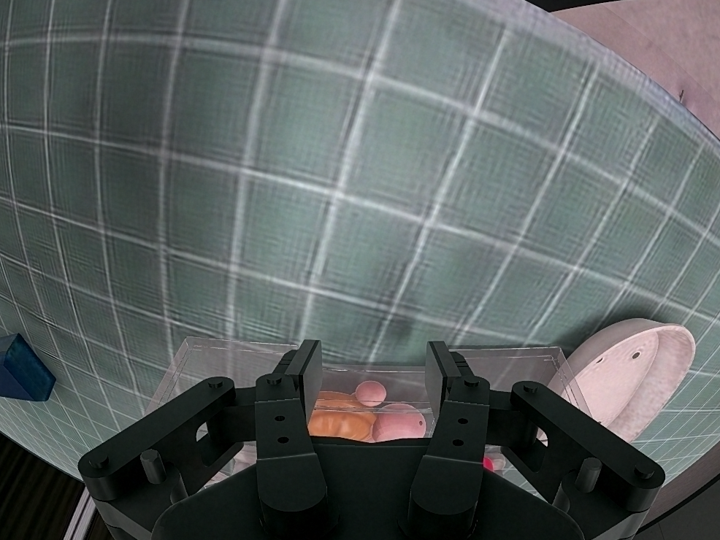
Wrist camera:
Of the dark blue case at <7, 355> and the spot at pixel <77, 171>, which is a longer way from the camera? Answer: The dark blue case at <7, 355> is the more distant one.
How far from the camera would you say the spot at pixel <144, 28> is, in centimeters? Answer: It's roughly 10.2 cm from the lens.
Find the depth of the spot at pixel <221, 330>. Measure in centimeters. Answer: 18.3 cm.
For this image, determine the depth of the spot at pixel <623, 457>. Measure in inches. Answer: 2.4 in or so.
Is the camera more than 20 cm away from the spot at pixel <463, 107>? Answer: No.
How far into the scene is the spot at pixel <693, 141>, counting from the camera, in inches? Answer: I'd estimate 4.3 in.
